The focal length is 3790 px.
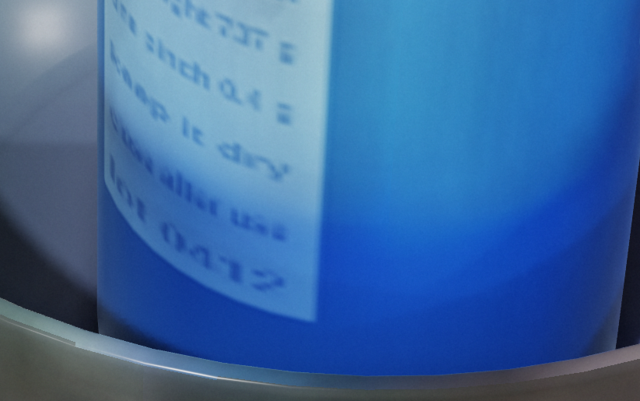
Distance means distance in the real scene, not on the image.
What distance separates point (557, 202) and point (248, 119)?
42mm

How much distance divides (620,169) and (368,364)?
0.041 metres

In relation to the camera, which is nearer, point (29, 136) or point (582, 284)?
point (582, 284)

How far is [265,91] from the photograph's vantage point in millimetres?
455

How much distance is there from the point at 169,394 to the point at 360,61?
47mm

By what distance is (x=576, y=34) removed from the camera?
45.6 cm

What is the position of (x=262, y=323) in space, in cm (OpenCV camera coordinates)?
(-0.7, 1.6, 48.1)

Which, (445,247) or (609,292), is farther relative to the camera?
(609,292)

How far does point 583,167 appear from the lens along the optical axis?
0.474 metres

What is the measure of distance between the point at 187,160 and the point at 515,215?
41 millimetres

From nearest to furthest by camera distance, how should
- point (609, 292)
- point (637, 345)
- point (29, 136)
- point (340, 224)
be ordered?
point (637, 345)
point (340, 224)
point (609, 292)
point (29, 136)

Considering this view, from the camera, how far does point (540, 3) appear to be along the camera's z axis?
448 millimetres

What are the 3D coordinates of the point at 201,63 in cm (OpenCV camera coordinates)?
(-1.4, -1.7, 45.8)

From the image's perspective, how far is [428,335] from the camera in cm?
47.9

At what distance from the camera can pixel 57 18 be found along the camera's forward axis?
1.846 feet

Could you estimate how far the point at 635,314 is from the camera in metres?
0.528

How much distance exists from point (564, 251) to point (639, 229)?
6.1 centimetres

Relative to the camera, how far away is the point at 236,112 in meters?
0.459

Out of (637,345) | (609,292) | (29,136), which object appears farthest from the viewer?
(29,136)

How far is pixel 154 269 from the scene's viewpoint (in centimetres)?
48.8

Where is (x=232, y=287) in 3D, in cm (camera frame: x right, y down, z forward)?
(-1.1, 1.1, 47.9)
